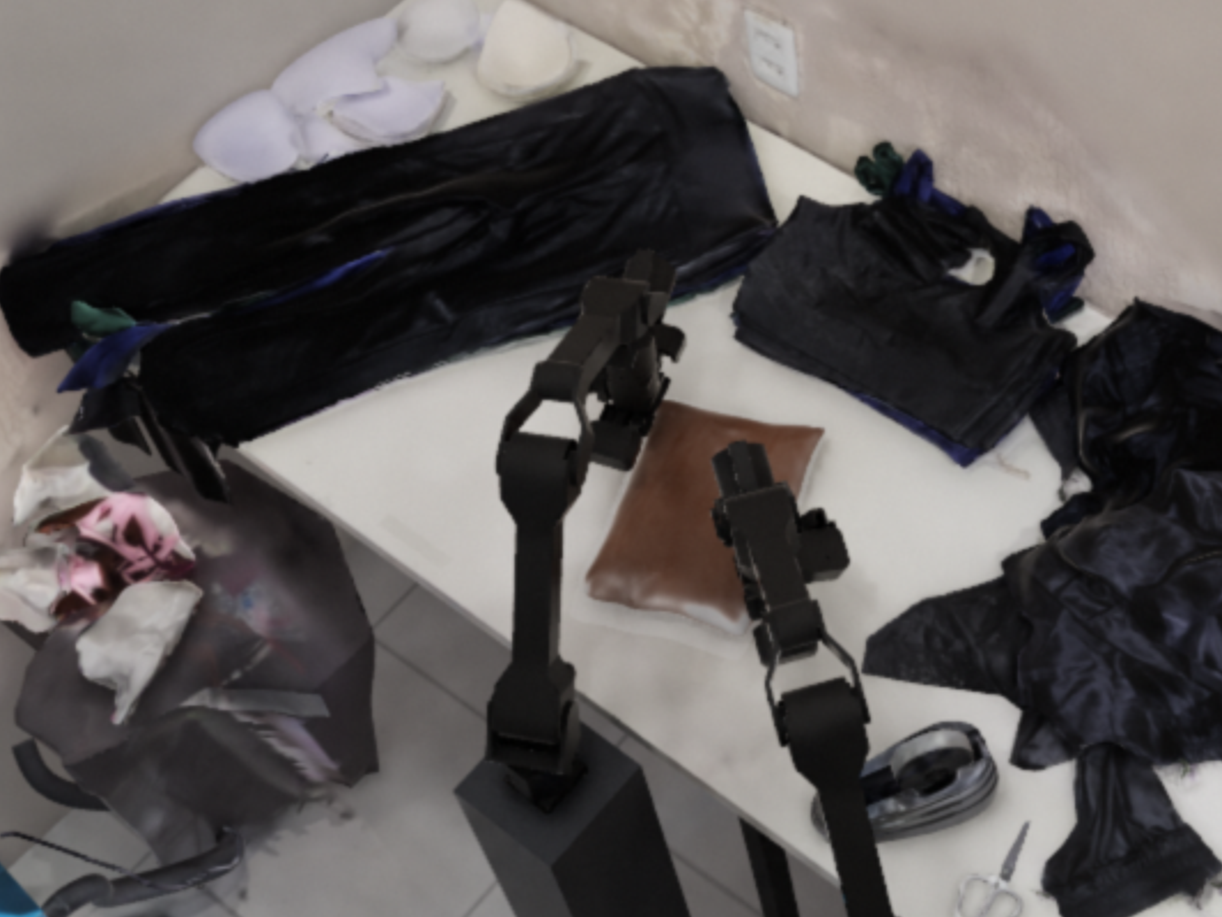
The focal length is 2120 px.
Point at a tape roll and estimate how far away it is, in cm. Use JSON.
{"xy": [922, 766], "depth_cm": 208.9}
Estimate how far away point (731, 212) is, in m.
2.567
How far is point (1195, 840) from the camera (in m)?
2.077
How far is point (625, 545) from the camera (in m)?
2.308
